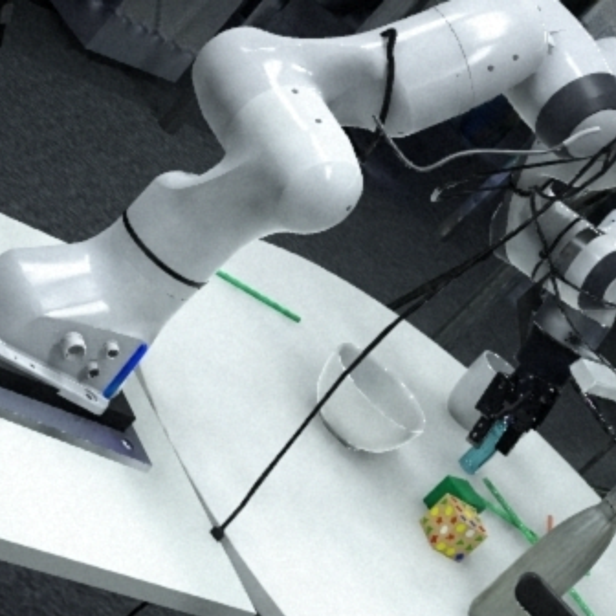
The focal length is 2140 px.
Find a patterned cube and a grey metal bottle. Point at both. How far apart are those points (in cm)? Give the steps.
Patterned cube: pixel (448, 528), depth ≈ 267.8 cm
Grey metal bottle: pixel (561, 567), depth ≈ 254.5 cm
Difference in the image plane ≈ 13.5 cm
Depth difference = 267.8 − 254.5 = 13.3 cm
Total distance = √(difference in the image plane² + depth difference²) = √(13.5² + 13.3²) = 19.0 cm
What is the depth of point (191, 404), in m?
2.467
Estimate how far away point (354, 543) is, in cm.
252.1
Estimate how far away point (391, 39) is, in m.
2.120
